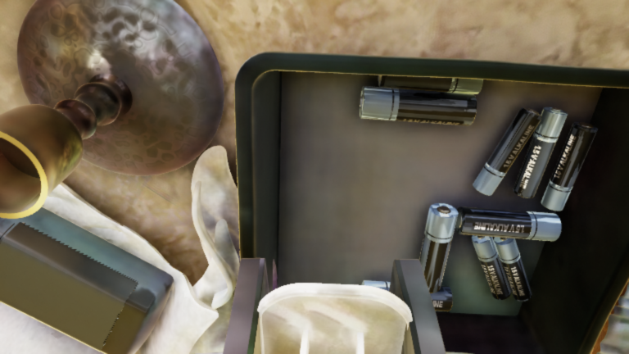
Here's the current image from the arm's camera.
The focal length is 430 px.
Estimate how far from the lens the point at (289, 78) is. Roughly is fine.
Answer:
About 19 cm
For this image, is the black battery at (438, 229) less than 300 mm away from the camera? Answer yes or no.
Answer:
Yes
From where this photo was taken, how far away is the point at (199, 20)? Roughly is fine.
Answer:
About 19 cm
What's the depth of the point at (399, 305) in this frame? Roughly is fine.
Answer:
About 10 cm
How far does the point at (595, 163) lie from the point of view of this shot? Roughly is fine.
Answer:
About 20 cm
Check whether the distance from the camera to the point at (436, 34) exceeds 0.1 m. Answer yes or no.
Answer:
Yes
